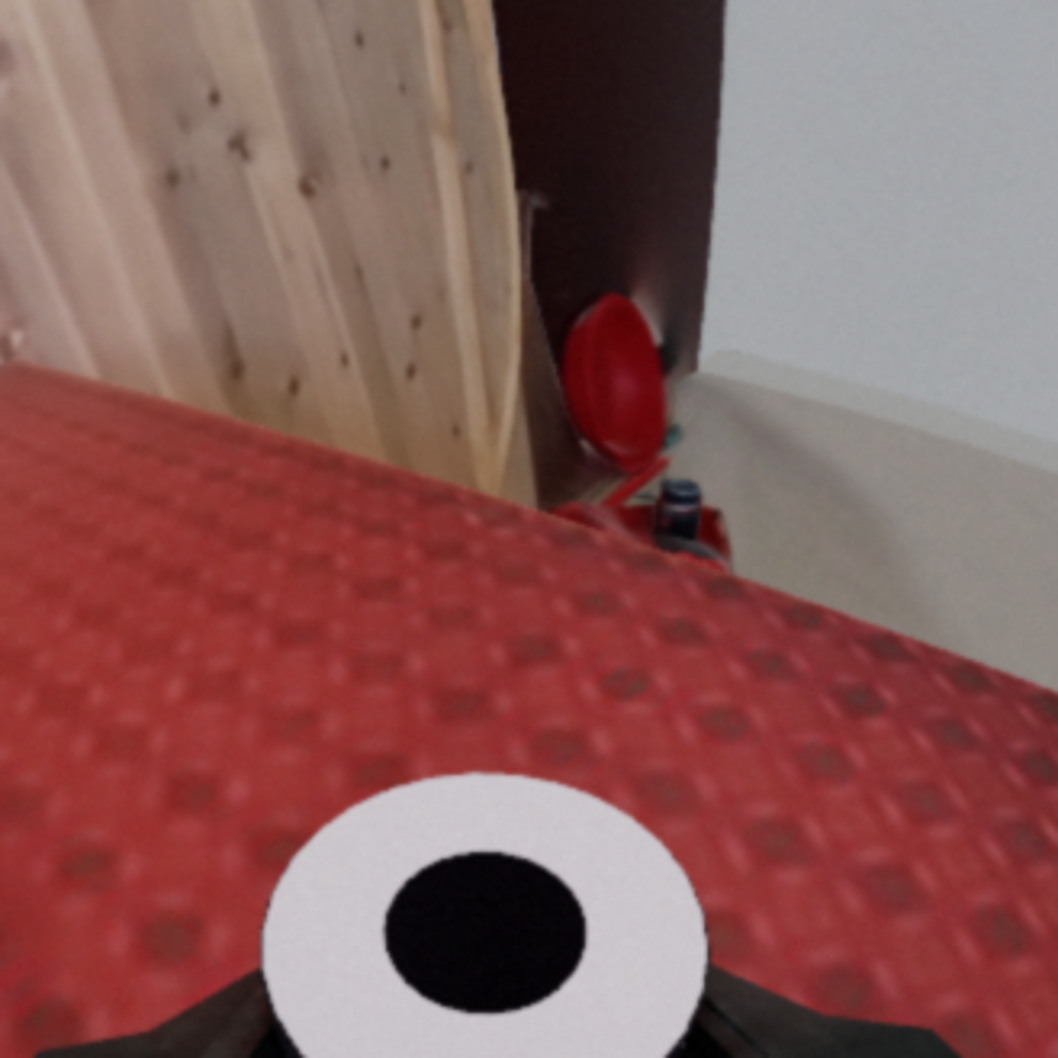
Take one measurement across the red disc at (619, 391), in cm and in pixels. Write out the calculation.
Physical size ≈ 44.4 cm
Endpoints: (595, 292), (638, 466)
Apparent size = sqrt((638 - 595)^2 + (466 - 292)^2) = 179 px
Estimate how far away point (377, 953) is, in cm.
4.9
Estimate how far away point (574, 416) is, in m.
1.907
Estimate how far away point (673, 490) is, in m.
1.434
